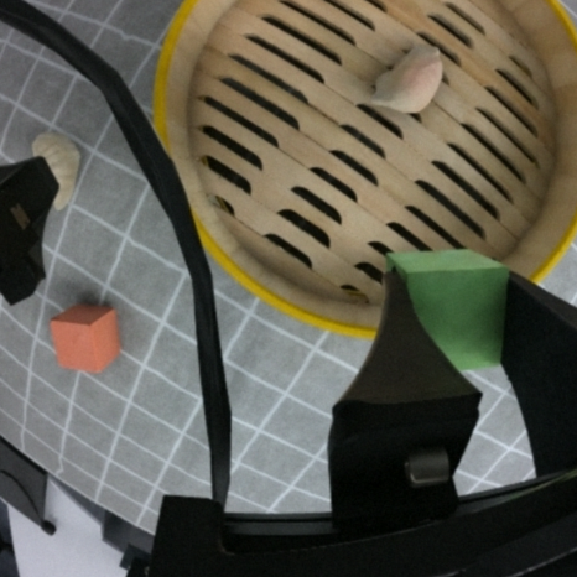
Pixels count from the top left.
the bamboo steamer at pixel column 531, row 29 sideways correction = Right: 8.2 cm.
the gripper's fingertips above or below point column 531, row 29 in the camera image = Below.
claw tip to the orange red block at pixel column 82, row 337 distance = 20.7 cm.
